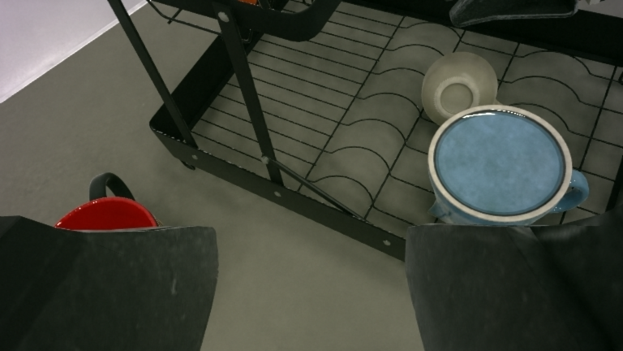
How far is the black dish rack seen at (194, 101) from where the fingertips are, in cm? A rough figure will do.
~42 cm
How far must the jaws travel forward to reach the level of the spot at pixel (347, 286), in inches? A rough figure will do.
~8 in
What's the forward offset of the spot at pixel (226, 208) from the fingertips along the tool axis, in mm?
~281 mm
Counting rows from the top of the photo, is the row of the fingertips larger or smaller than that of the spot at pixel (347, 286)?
Smaller
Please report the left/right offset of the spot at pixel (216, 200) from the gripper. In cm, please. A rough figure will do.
Left 10 cm
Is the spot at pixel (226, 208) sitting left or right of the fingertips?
Left
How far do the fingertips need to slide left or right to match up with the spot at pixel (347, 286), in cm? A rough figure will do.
Right 3 cm
